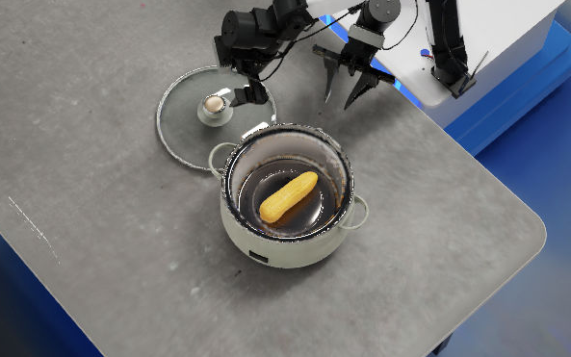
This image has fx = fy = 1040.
> If I drew a straight line from the yellow corn @ x=281, y=204 to the spot at pixel x=288, y=138, how long would it be?
(a) 0.2 ft (b) 0.8 ft (c) 0.4 ft (d) 1.6 ft
c
> If I drew a straight line from the spot at pixel x=297, y=56 to the green pot @ x=313, y=225, how long would it be?
(a) 1.3 ft (b) 2.9 ft
a
> If I drew a straight line from the spot at pixel x=194, y=331 to the spot at pixel x=482, y=29, how long would it be?
(a) 2.8 ft (b) 4.5 ft (c) 1.7 ft
a
> If I drew a straight line from the spot at pixel x=366, y=36 to the spot at pixel x=447, y=196, how long would it be?
(a) 1.1 ft (b) 0.2 ft (c) 0.6 ft (d) 0.3 ft
a
> How far into the scene is the yellow corn @ x=281, y=204, counting from the camera?
(a) 1.9 ft (b) 11.2 ft (c) 3.4 ft (d) 6.2 ft
d
> Along the viewing direction, how far away is the green pot @ x=313, y=225?
(a) 29.3 ft (b) 6.3 ft (c) 13.5 ft (d) 2.9 ft
b
